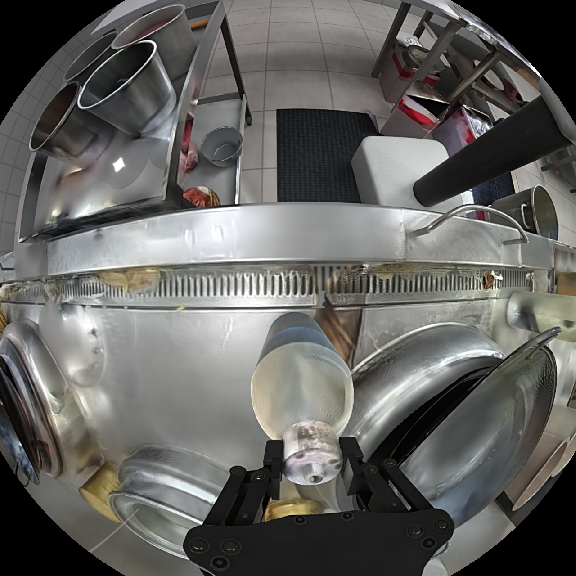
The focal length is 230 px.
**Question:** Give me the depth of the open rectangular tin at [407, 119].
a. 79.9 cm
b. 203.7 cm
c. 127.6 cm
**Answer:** a. 79.9 cm

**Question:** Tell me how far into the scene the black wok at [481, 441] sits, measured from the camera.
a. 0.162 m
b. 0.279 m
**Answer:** b. 0.279 m

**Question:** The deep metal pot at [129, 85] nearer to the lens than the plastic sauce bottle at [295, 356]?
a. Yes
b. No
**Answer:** b. No

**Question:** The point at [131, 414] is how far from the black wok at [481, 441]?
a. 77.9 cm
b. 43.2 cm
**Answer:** a. 77.9 cm

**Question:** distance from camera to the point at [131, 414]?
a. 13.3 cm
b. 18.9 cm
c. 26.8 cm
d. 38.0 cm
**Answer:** d. 38.0 cm

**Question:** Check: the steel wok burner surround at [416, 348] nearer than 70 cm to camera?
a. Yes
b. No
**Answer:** a. Yes

